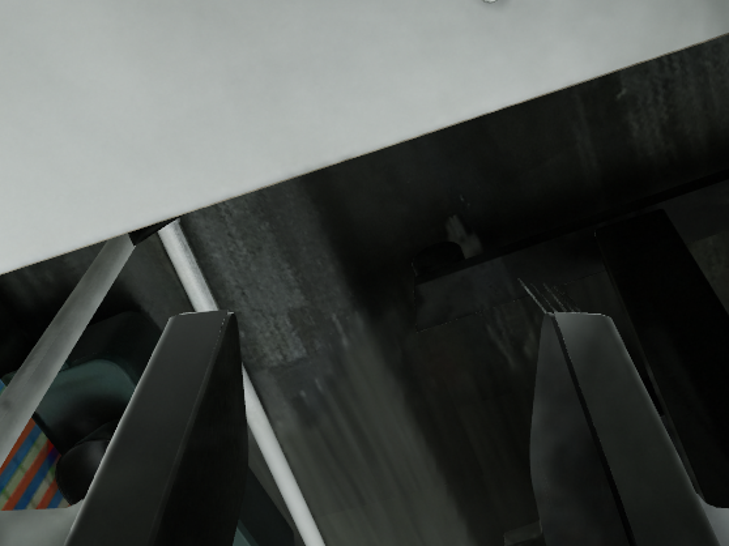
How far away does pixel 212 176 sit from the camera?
0.890 ft

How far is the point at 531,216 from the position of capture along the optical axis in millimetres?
1186

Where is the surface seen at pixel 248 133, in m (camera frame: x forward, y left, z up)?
(0.264, 0.036, 0.044)

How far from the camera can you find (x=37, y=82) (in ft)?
0.85

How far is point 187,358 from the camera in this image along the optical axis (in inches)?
3.07

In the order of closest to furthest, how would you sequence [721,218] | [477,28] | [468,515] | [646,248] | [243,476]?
1. [243,476]
2. [477,28]
3. [646,248]
4. [721,218]
5. [468,515]

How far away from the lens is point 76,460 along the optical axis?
1.13 metres

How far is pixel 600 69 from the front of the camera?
247mm

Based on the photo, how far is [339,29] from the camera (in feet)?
0.81

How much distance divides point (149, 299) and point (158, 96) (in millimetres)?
1070

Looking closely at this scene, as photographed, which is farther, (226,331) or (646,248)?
(646,248)

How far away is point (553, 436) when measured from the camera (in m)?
0.08

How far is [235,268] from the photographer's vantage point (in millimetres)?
1256

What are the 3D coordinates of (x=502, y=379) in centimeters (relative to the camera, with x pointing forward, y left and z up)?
(132.4, -21.9, -16.9)

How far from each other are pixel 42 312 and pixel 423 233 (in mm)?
608

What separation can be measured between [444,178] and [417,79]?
92.3cm

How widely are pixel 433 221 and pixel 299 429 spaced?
1.441 feet

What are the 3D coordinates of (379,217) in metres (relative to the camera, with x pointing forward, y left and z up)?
(1.201, -0.022, 0.080)

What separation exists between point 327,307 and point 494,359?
0.28m

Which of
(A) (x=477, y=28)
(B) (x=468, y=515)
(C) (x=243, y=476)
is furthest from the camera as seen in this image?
(B) (x=468, y=515)

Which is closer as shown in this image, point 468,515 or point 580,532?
point 580,532

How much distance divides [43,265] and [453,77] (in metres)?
1.14
